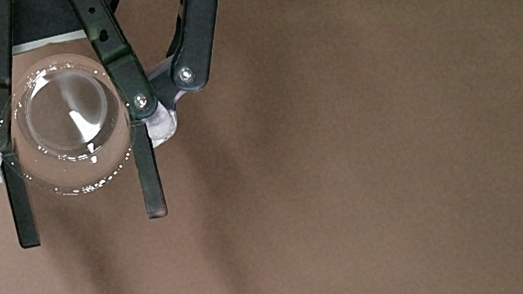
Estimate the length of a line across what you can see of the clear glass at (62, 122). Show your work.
Real size ≈ 4.8 cm
Opposite edges: (12, 92), (127, 161)
Size in the image = √((127 - 12)² + (161 - 92)²) = 134 px
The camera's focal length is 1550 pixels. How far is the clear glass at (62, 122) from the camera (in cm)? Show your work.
Distance = focal length × real size / size in the image = 1550 × 4.8 / 134 = 55.5 cm
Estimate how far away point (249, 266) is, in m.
0.668
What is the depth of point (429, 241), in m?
0.666
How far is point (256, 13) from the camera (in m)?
0.705
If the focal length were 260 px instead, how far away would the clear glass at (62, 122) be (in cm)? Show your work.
Distance = focal length × real size / size in the image = 260 × 4.8 / 134 = 9.3 cm
